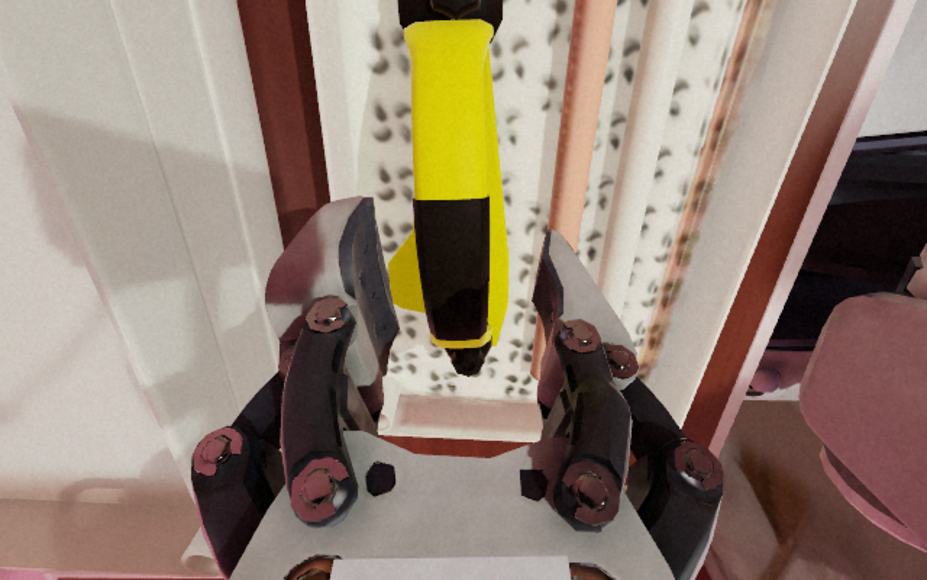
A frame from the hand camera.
How far is the white pipe at x=648, y=128 from my fingertips?
=> Something like 9 cm.
How big is the gap between the gripper tips and the spot at pixel x=242, y=154?
=> That's about 10 cm.
Along the gripper's forward direction, how far do the fingertips have left to the spot at pixel x=713, y=21?
=> 8 cm forward.
